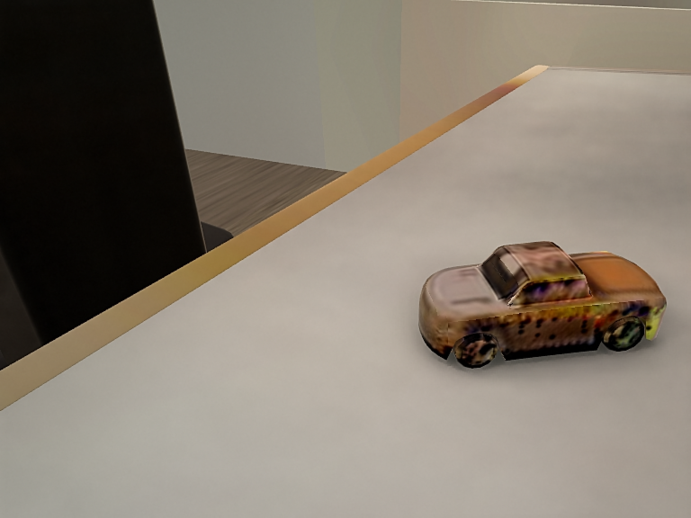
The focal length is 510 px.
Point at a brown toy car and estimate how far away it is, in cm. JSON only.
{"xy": [536, 298], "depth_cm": 13.0}
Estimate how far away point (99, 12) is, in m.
0.33
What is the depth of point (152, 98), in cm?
37.1
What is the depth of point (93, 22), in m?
0.33
